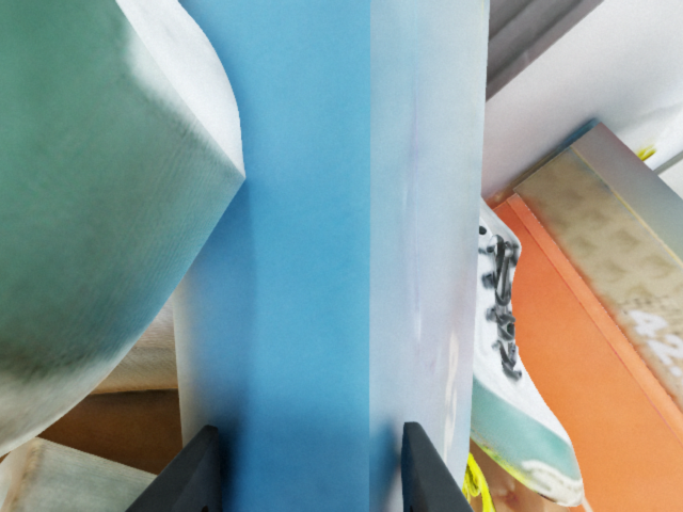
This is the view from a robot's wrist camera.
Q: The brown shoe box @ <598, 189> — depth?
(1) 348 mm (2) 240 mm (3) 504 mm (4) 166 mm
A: 3
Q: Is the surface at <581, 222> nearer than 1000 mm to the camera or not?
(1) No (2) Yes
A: 2
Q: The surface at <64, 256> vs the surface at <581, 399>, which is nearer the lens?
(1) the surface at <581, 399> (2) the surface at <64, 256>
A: 2
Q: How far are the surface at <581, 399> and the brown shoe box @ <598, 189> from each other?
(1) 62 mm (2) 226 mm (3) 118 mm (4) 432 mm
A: 2
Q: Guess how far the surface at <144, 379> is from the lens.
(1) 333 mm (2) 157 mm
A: 2
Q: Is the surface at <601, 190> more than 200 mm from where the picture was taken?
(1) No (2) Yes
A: 2
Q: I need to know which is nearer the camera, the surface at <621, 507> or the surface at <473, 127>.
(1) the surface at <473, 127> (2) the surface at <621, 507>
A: 1
